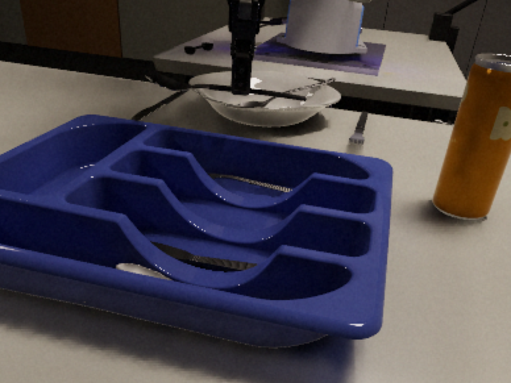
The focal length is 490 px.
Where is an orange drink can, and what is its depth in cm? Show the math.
Position in the image: (455, 194)
Edges: (457, 217), (510, 55)
Apparent size = √((510 - 457)² + (217 - 55)²) = 170 px
Real size ≈ 15.6 cm
Distance from the camera = focal length × real size / apparent size = 490 × 15.6 / 170 = 45.0 cm
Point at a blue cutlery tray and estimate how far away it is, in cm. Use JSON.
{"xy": [312, 271], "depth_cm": 33.0}
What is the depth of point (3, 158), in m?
0.427
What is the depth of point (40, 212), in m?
0.364
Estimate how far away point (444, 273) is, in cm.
40.6
